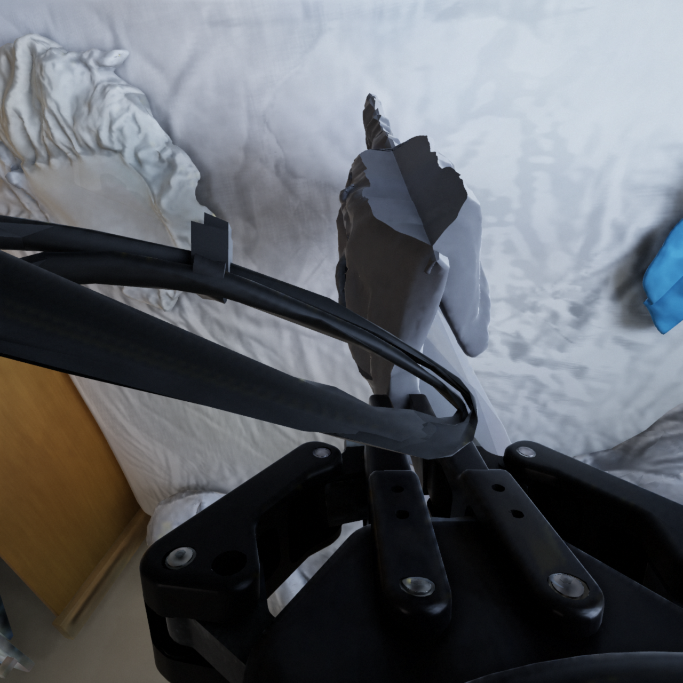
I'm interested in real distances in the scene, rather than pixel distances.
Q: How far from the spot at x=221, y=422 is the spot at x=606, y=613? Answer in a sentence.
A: The 3D distance between the spot at x=606, y=613 and the spot at x=221, y=422 comes to 107.4 centimetres.
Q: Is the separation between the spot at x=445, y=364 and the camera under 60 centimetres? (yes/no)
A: yes
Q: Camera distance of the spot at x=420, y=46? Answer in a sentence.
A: From the lens, the spot at x=420, y=46 is about 55.0 centimetres away.
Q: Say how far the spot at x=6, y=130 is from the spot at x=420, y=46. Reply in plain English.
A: Straight-line distance, the spot at x=6, y=130 to the spot at x=420, y=46: 68.1 centimetres.
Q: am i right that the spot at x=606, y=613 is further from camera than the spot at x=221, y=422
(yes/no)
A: no
